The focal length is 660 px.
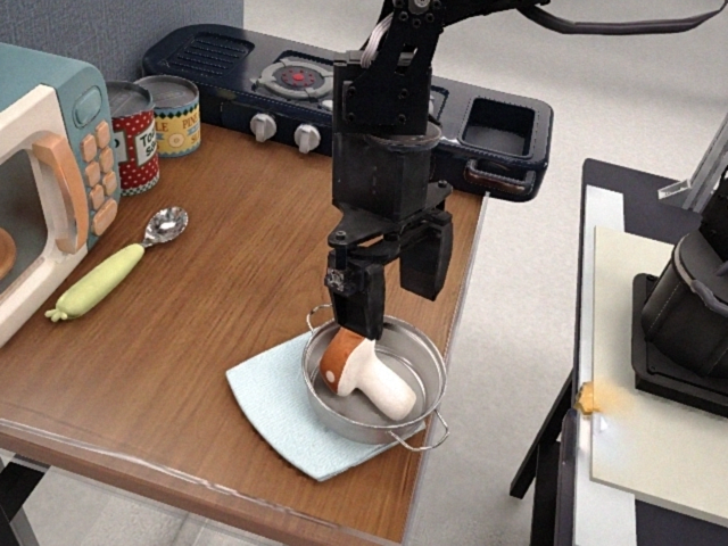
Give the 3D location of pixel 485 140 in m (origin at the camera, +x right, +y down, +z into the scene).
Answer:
(0.136, -0.149, 0.748)

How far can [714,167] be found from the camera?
2.303 ft

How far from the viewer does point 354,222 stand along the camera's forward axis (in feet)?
1.131

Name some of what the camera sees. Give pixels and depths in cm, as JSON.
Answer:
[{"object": "green-handled utensil", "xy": [120, 267], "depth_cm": 52.6}]

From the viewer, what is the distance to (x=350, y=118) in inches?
12.29

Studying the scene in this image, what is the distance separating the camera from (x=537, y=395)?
1.385 m

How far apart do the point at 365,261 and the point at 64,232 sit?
28.8cm

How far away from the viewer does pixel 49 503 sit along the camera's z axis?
3.563 ft

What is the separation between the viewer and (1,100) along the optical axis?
0.430 meters

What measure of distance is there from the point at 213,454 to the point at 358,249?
188 mm

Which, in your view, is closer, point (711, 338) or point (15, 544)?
point (711, 338)

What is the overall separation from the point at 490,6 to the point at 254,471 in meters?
0.308

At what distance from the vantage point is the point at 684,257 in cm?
47.5

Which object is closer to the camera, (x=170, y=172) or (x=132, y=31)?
(x=170, y=172)

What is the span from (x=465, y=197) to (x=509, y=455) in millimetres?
742

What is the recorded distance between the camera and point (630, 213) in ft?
2.343

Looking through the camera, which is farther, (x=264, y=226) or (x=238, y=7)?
(x=238, y=7)

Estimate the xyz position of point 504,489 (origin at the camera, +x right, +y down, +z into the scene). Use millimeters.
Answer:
(256, 395, 1213)
